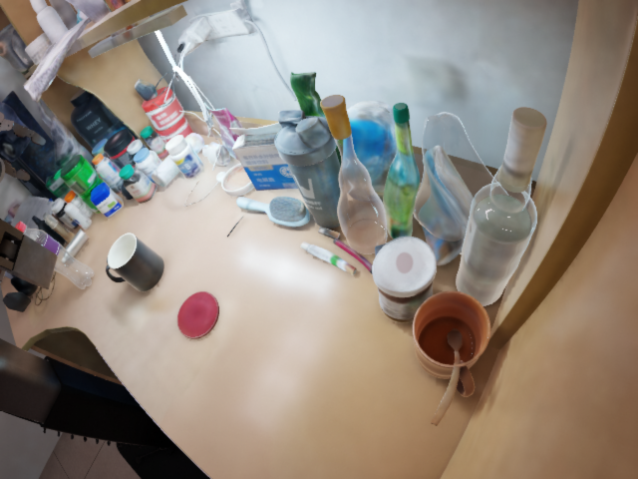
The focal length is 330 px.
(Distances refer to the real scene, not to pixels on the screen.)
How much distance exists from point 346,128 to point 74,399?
2.687ft

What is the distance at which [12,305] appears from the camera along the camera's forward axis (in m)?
0.70

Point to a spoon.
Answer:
[446, 402]

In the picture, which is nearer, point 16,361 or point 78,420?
point 16,361

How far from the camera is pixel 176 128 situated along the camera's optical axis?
86.2 cm

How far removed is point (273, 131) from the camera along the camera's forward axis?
609 millimetres

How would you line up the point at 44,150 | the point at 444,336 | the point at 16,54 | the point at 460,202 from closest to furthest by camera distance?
the point at 460,202
the point at 444,336
the point at 16,54
the point at 44,150

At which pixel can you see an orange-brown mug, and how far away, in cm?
(440, 352), 43.7 cm

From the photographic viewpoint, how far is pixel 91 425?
61.5 centimetres

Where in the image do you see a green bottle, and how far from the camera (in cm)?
[401,225], 52.3 cm

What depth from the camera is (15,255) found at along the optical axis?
19.5 centimetres

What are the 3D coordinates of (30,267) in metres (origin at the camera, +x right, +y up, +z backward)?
(-0.250, -0.025, -0.209)

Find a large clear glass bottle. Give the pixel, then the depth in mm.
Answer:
[506, 206], 299 mm

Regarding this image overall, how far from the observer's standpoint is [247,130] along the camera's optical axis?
59.5 centimetres

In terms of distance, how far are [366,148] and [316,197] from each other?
118 millimetres

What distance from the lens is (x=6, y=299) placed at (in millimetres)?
686

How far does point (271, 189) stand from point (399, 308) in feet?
1.32

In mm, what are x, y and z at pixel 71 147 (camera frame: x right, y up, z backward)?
(-876, 326, -908)

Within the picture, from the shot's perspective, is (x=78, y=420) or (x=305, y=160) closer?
(x=305, y=160)

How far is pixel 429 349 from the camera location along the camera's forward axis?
444 mm

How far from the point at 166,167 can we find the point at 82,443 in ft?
5.30

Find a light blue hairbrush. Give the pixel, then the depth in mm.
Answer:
(286, 206), 625 mm
